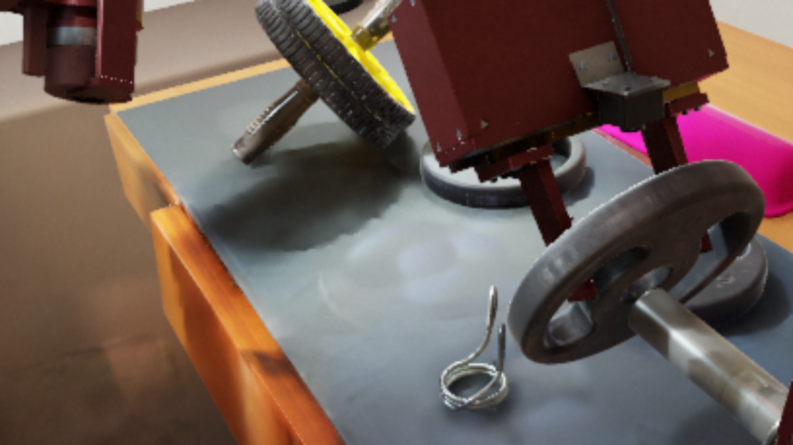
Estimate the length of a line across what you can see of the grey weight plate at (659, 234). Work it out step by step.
Actual span ≈ 14.1 cm
Edge pixels: (513, 340), (753, 180)
Span in pixels = √((753 - 513)² + (340 - 180)²) = 288 px
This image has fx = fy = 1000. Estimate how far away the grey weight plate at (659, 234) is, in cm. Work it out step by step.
Depth = focal length · actual span / span in pixels = 1000 · 14.1 / 288 = 49.0 cm
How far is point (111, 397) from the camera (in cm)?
140.3
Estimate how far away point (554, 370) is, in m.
0.652
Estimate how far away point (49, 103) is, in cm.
117.1
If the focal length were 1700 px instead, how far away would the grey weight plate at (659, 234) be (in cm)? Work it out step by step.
Depth = focal length · actual span / span in pixels = 1700 · 14.1 / 288 = 83.2 cm
